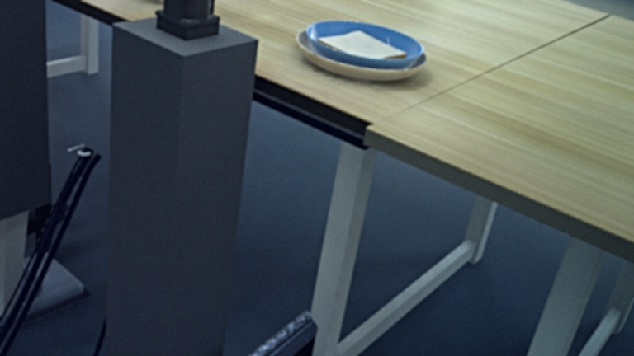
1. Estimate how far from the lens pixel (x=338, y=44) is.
~1.21 meters
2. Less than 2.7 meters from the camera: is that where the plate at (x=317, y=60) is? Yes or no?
Yes
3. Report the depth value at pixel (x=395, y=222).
~2.28 meters
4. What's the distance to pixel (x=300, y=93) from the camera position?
~1.07 meters
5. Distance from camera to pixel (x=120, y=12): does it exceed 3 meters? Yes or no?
No
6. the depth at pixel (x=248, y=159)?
~2.51 meters
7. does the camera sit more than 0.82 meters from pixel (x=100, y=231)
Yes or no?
Yes
